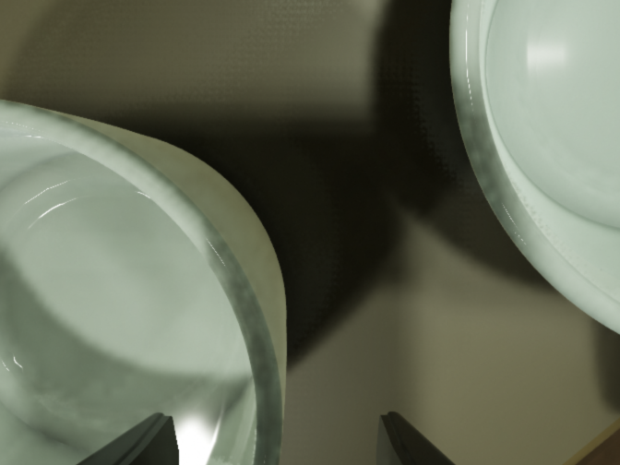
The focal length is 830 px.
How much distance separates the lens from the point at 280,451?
0.390 feet

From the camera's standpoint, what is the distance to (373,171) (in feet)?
0.596

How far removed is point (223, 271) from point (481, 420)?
0.097m

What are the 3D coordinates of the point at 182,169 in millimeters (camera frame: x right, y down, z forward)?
(-20, -10, 133)

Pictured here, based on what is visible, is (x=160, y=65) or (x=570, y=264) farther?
(x=160, y=65)

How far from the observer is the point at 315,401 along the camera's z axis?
19.1cm

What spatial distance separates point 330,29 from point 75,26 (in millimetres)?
56

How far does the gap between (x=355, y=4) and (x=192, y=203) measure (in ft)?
0.264

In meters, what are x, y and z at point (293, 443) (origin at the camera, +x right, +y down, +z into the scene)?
(-0.004, 0.049, 0.193)

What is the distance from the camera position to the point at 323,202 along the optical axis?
7.24 inches

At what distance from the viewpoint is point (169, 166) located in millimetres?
125

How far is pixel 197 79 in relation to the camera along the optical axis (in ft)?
0.597

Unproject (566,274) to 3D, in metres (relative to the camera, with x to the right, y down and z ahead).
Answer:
(0.034, 0.006, 0.110)

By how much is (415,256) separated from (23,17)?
0.101m

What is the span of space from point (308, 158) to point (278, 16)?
0.031 metres

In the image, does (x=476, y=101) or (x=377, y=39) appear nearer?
(x=476, y=101)

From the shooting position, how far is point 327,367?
19.0cm

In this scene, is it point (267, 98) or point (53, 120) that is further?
point (267, 98)

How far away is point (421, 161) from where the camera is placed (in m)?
0.180

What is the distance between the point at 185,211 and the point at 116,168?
0.44 inches

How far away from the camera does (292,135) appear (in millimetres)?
182
